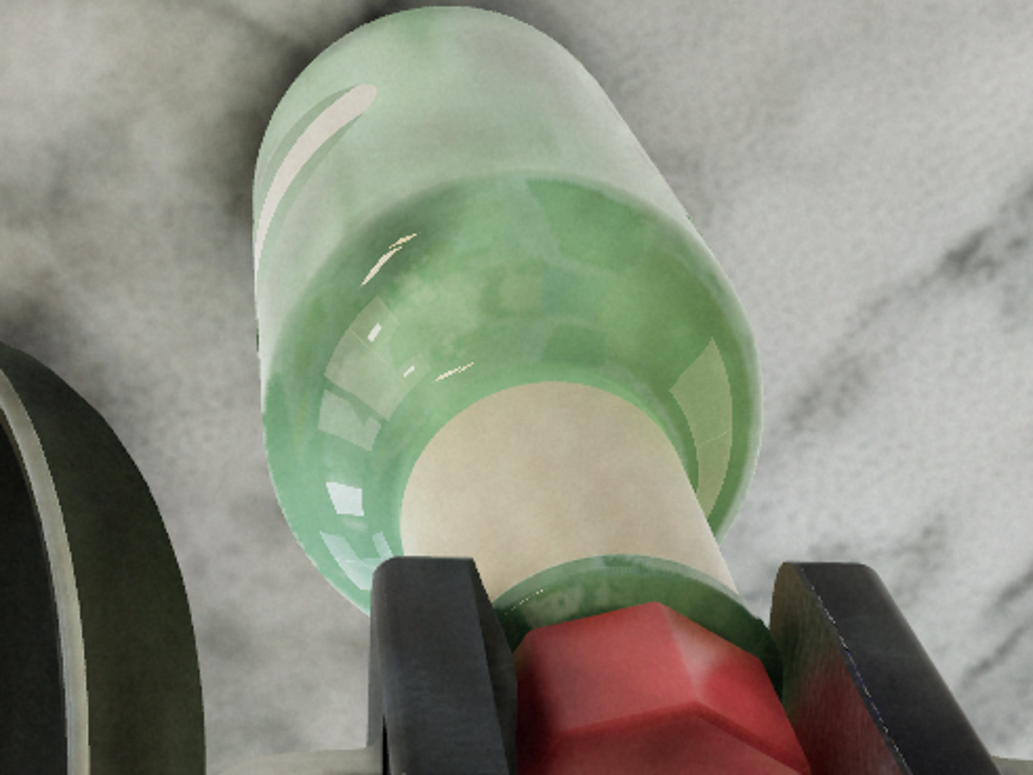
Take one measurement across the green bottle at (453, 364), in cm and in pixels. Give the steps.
True span ≈ 4.7 cm
Endpoints: (261, 378), (757, 344)
Span in pixels = √((757 - 261)² + (378 - 344)²) = 497 px
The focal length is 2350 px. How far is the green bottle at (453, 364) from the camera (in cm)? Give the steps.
Depth = focal length × true span / span in pixels = 2350 × 4.7 / 497 = 22.2 cm
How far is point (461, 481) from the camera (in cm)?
19.1
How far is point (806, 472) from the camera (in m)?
0.331
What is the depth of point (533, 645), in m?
0.162
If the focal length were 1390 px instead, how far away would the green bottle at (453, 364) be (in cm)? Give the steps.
Depth = focal length × true span / span in pixels = 1390 × 4.7 / 497 = 13.1 cm
